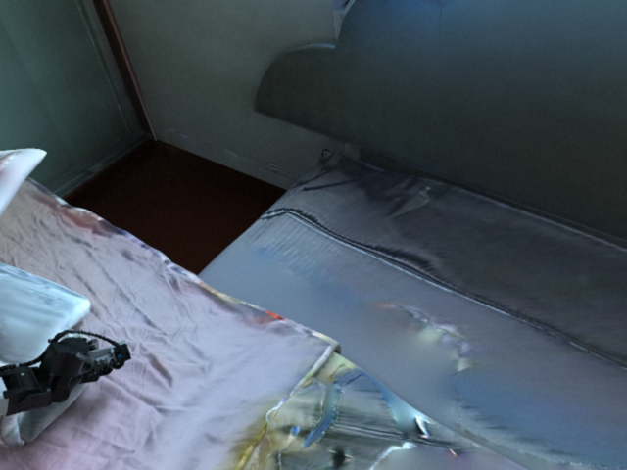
What distance separates the crumpled patterned blanket at (312, 406) from the camera (cm)? Tell me briefly.
Roughly 120 centimeters from the viewpoint.
How far off is the point at (22, 55) from whoever took this picture (cm)? Tell me briefly.
The depth is 214 centimeters.
In terms of distance from the camera, by what margin does the point at (167, 241) exceed the point at (260, 320) (cm)? Tell me briefly.
About 83 centimeters.
Checking: how far is the point at (607, 359) from my camera right now (cm)? Tell me briefly.
127 centimeters from the camera.
